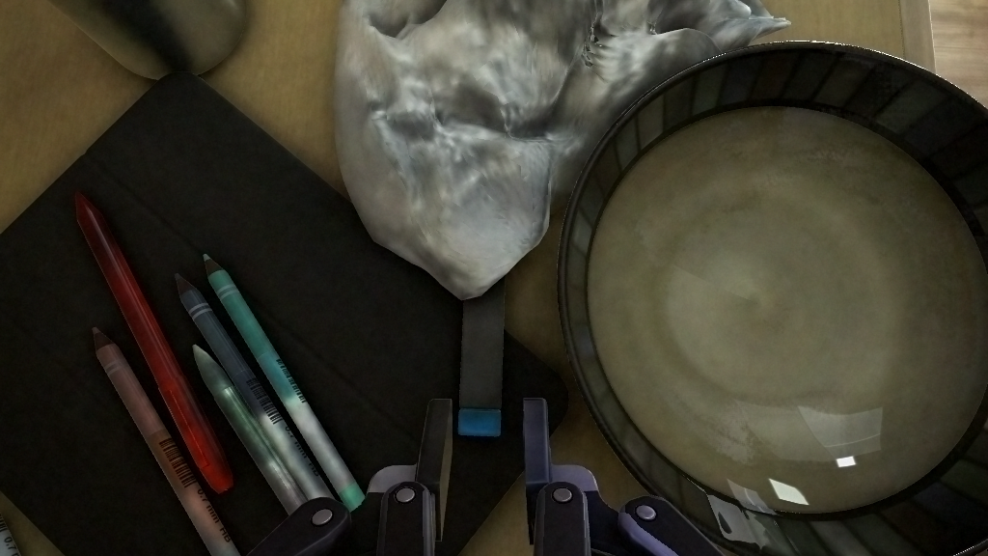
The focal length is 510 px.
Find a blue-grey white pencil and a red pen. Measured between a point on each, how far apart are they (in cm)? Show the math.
Blue-grey white pencil: at (251, 388), depth: about 22.1 cm
Red pen: at (203, 444), depth: about 21.4 cm
Gap across the image: about 2.8 cm
Depth gap = 22.1 - 21.4 = 0.7 cm
Straight-line distance = sqrt(gap across the image^2 + depth gap^2) = sqrt(2.8^2 + 0.7^2) = 2.9 cm
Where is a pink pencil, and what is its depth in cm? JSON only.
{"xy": [142, 412], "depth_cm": 21.9}
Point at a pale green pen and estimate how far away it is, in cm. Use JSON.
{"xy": [260, 443], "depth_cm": 21.6}
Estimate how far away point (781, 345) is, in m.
0.239
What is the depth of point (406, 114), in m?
0.203
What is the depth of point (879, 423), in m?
0.220
